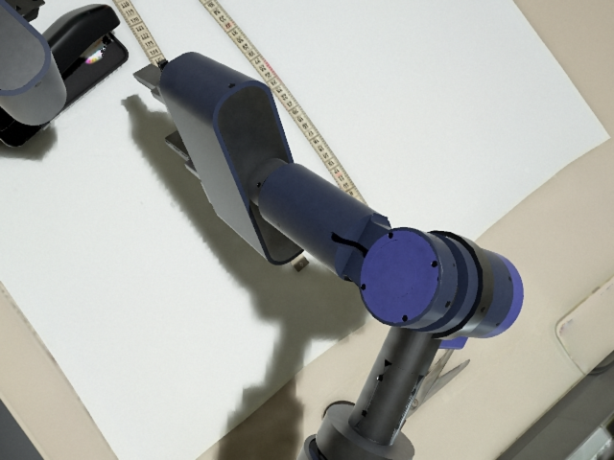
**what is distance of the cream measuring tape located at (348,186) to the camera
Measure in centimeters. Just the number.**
71.1

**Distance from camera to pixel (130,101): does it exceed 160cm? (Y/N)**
N.

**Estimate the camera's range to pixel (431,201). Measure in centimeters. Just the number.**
73.8

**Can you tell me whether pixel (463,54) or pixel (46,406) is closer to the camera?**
pixel (46,406)

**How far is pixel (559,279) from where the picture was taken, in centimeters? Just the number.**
76.6

